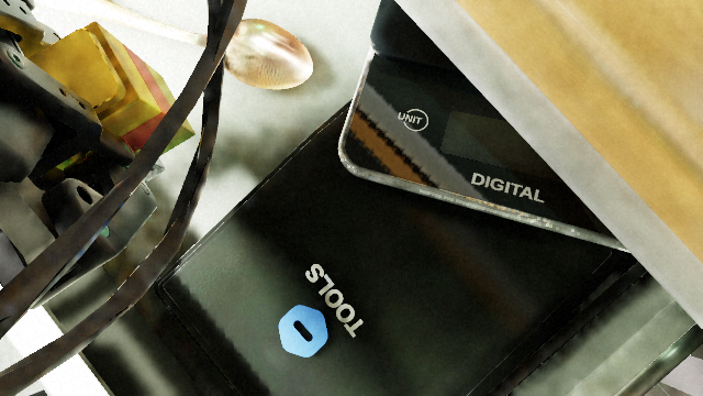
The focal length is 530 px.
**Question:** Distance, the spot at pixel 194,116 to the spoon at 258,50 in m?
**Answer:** My estimate is 0.047 m.

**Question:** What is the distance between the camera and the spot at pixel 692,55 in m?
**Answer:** 0.112 m, roughly.

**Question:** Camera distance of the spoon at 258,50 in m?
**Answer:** Around 0.274 m.

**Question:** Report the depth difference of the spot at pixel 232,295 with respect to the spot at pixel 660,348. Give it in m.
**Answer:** Roughly 0.045 m farther from the camera.

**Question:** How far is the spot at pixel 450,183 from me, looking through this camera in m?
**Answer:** I'd say 0.220 m.

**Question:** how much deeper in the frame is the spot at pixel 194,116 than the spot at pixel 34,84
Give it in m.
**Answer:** Close to 0.136 m.

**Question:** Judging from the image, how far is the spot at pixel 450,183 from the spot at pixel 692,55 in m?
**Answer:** Estimated: 0.115 m.

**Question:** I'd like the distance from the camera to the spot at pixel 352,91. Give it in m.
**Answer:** It's about 0.270 m away.

